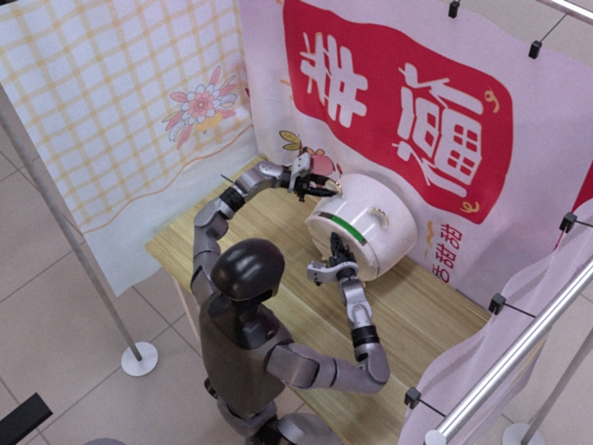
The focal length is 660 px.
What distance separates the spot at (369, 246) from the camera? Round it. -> about 5 feet
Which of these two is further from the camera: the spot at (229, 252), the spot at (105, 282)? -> the spot at (105, 282)
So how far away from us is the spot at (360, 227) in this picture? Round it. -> about 5 feet
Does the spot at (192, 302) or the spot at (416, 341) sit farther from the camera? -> the spot at (192, 302)
